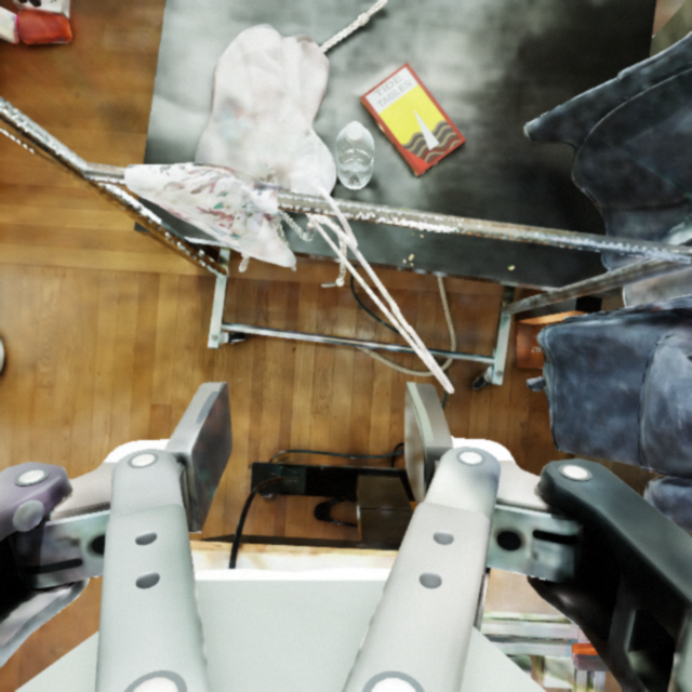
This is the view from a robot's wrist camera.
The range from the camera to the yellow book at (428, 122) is forty inches.
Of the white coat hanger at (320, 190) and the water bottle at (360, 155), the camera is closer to the white coat hanger.
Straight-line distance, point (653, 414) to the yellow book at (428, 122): twenty-seven inches.
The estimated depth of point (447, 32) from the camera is forty-one inches.
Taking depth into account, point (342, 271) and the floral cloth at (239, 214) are eighteen inches apart.
